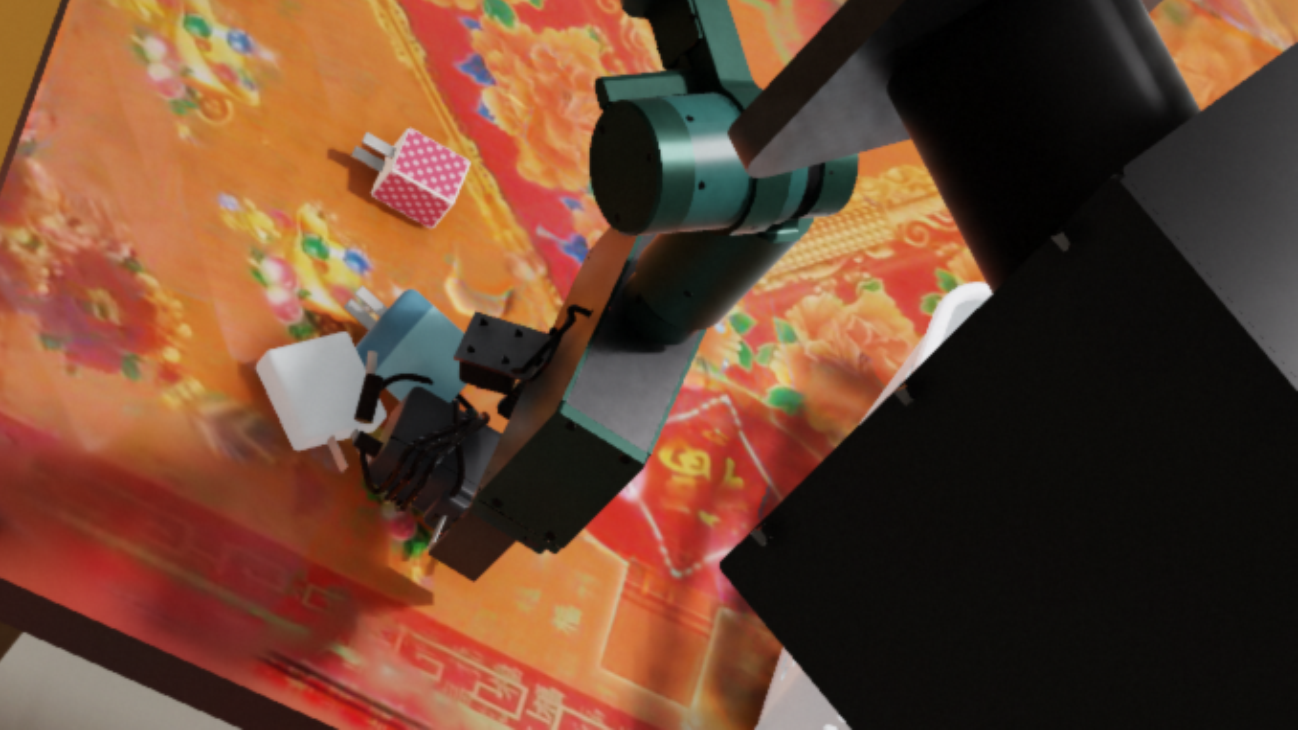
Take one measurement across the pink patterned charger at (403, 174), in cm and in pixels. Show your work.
Actual span ≈ 3.6 cm
Endpoints: (387, 204), (426, 136)
Span in the image = √((426 − 387)² + (204 − 136)²) = 78 px
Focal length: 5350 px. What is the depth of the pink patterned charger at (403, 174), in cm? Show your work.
Depth = focal length × actual span ÷ span in the image = 5350 × 3.6 ÷ 78 = 246.9 cm
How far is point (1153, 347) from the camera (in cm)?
168.7
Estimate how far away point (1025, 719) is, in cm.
180.8
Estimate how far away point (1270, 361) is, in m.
1.655
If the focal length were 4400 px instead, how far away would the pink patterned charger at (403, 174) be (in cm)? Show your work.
Depth = focal length × actual span ÷ span in the image = 4400 × 3.6 ÷ 78 = 203.1 cm
